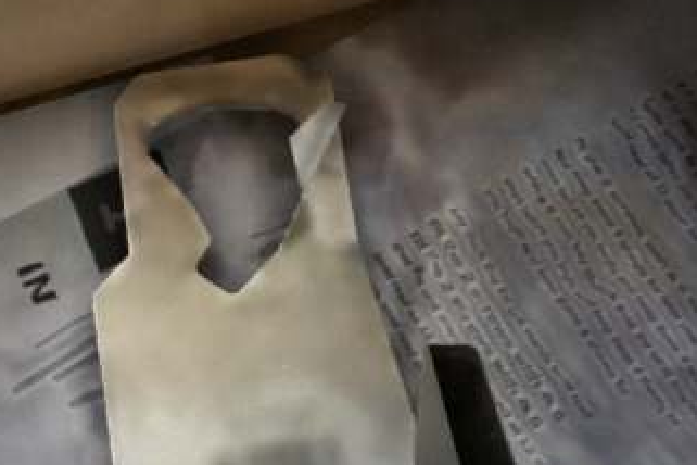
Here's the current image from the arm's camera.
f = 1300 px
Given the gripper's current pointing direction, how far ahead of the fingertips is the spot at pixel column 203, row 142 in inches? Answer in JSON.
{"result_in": 3.6}
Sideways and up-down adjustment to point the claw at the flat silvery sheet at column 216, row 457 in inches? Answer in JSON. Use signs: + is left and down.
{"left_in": -0.3, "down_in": 1.7}
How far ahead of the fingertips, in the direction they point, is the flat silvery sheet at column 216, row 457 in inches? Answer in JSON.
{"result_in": 1.3}
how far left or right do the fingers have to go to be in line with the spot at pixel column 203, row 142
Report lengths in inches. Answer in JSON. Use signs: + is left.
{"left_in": -0.2}
